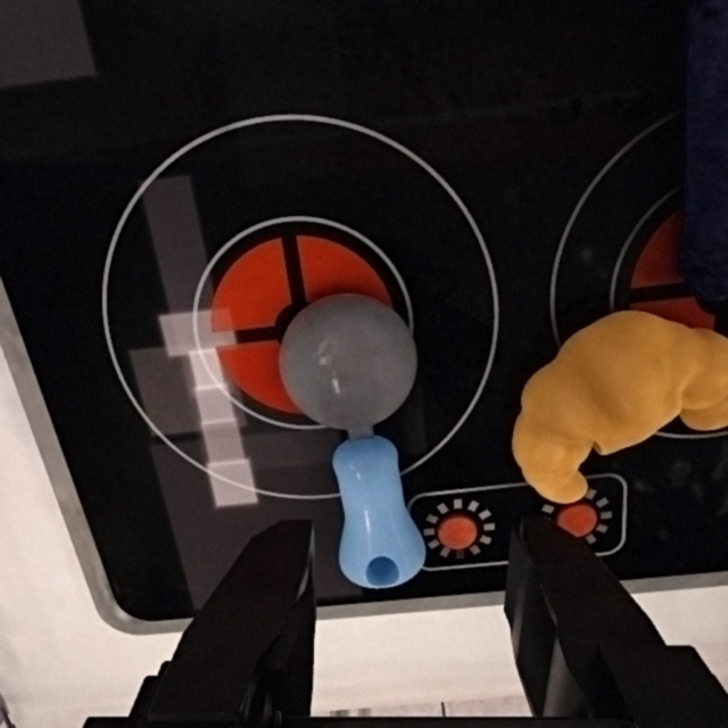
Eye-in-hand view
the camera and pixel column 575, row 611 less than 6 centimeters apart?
No
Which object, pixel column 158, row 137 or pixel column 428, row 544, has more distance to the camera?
Pixel column 428, row 544
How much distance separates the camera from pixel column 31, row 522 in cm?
~17.6 centimeters
